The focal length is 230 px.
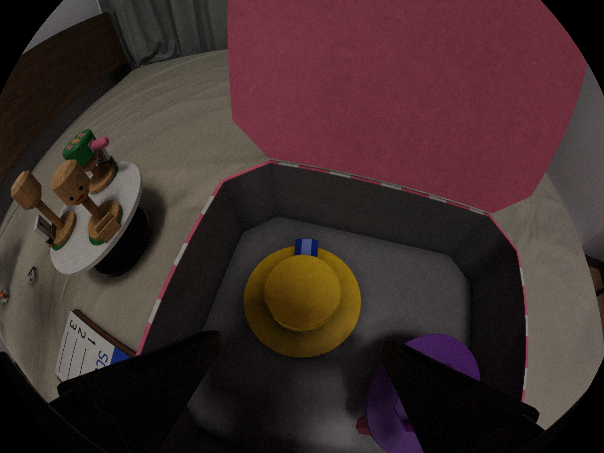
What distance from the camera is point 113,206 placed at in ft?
0.64

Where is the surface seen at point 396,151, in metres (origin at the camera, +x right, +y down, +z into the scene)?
(0.056, -0.045, 0.121)

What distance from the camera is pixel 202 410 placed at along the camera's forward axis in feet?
0.37

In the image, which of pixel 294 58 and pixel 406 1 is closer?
pixel 406 1

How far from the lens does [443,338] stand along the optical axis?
0.10 m

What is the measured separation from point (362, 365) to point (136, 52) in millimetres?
1622

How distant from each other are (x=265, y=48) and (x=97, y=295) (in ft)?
1.18

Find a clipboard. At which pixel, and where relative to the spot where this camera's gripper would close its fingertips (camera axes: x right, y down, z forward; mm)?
(88,322), offset (-294, 78, 106)

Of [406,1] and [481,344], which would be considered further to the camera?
[481,344]

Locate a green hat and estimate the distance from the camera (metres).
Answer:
(79, 149), 0.164 metres

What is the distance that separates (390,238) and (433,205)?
0.06 metres

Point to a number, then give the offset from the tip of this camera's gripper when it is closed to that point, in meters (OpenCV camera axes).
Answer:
(46, 232), offset (-0.328, -0.045, 0.070)

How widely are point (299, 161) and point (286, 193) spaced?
0.04 m

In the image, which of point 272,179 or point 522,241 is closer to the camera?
point 272,179

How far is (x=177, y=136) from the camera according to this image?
0.41 metres

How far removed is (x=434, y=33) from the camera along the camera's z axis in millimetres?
68

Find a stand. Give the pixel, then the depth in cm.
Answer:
(70, 172), 12.3 cm

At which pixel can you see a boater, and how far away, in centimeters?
[309,280], 14.6 centimeters

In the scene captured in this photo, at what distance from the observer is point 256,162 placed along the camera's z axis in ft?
1.16

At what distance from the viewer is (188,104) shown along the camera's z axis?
497 millimetres

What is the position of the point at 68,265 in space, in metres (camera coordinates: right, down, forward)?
(-0.269, 0.045, 0.159)

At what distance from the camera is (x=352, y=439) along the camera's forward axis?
0.342 feet
